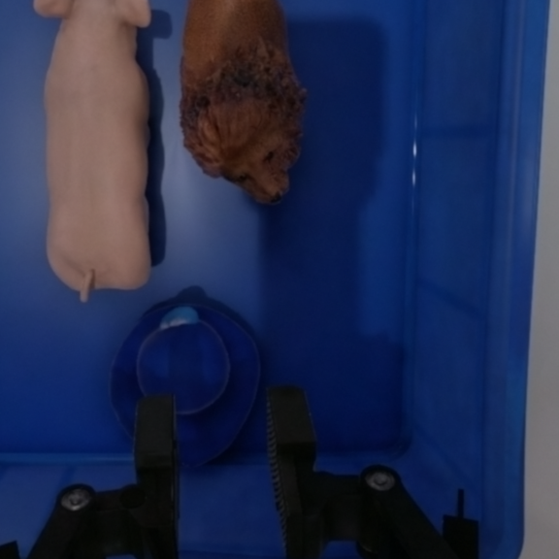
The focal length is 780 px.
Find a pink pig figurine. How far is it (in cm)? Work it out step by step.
Location: (115, 121)
Edges: (46, 129), (147, 123)
Span in pixels = √((147 - 46)² + (129 - 123)²) = 101 px
True span ≈ 2.8 cm
Distance = focal length · true span / span in pixels = 780 · 2.8 / 101 = 21.6 cm
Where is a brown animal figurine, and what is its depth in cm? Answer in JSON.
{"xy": [234, 141], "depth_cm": 18.3}
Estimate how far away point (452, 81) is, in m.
0.219
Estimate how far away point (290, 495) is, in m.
0.144
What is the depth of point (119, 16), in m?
0.207
